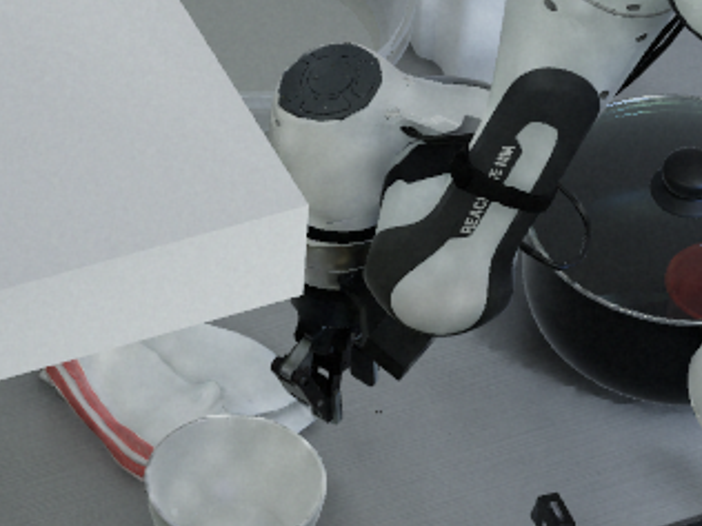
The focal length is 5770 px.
the point at [452, 27] depth value:
4.54 m
camera depth of the white bowl at [261, 493]:
4.22 m
depth at the point at [658, 493]:
4.27 m
point-to-point distance the point at [5, 458]–the white bowl at [261, 493]:
0.19 m
range to the point at [467, 316]:
3.83 m
depth to the point at [5, 458]:
4.26 m
